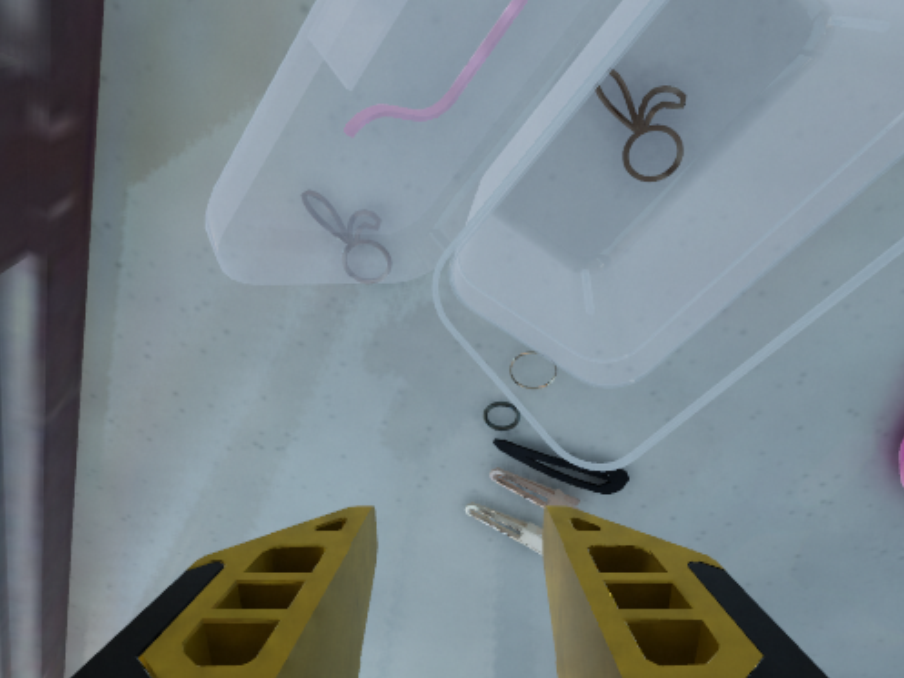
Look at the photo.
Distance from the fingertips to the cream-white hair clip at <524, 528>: 0.183 metres.
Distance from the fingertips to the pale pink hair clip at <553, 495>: 0.166 metres.
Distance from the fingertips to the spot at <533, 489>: 0.162 metres.
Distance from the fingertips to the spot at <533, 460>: 0.151 metres.
